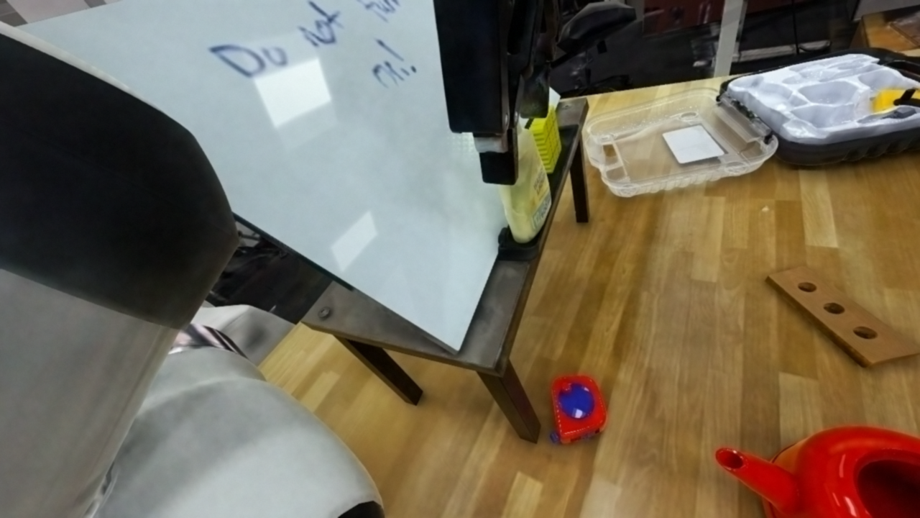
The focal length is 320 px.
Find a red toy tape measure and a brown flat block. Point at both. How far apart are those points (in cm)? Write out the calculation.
Red toy tape measure: pixel (587, 410), depth ≈ 32.0 cm
Brown flat block: pixel (789, 283), depth ≈ 36.0 cm
Difference across the image ≈ 27.0 cm
Depth difference = 36.0 - 32.0 = 4.0 cm
Straight-line distance = √(difference across the image² + depth difference²) = √(27.0² + 4.0²) = 27.3 cm
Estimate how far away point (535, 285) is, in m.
0.49
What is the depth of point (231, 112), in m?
0.21
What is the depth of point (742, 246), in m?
0.42
